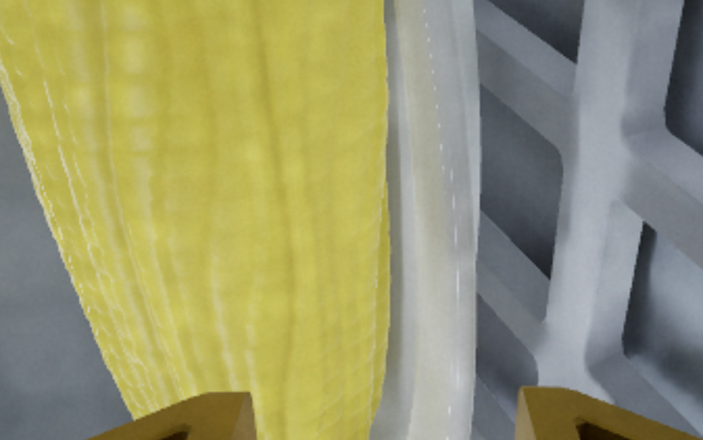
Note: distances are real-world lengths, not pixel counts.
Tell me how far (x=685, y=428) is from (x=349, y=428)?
2.46 inches

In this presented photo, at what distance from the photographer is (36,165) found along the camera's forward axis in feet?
0.421

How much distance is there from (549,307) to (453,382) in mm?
22

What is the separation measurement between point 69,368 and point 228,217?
0.181m

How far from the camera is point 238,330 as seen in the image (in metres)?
0.135

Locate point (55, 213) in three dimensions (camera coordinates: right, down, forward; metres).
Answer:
(-0.039, -0.001, 0.132)

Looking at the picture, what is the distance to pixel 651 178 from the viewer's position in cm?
9.4

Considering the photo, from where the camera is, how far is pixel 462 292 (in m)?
0.096

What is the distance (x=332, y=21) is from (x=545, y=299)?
4.4 cm

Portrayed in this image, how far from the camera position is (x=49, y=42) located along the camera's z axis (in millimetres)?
113

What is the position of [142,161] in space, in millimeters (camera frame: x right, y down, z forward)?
(-25, -7, 118)

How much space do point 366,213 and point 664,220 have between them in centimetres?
5.2

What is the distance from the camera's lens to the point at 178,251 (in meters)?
0.127

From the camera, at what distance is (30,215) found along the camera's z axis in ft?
0.842

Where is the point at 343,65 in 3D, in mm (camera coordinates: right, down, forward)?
(-1, -19, 122)

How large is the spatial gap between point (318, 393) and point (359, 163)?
3.6 cm

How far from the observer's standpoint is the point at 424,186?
0.321 ft

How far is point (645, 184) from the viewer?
9.5cm
